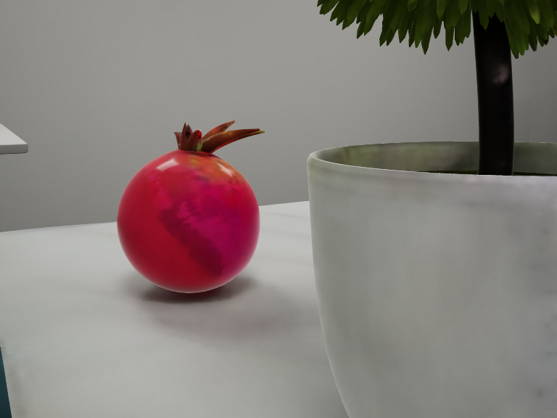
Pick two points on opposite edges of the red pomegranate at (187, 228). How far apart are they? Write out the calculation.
True span ~ 8.1 cm
Edge pixels: (185, 293), (192, 131)
Span in the image = sqrt((192 - 185)**2 + (293 - 131)**2) = 162 px
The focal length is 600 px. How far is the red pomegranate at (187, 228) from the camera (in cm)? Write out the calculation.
Depth = focal length * true span / span in the image = 600 * 8.1 / 162 = 30.0 cm
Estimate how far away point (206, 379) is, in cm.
21.7
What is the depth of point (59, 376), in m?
0.220
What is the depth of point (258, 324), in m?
0.268
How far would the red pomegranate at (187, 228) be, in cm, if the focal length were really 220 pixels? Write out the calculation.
Depth = focal length * true span / span in the image = 220 * 8.1 / 162 = 11.0 cm
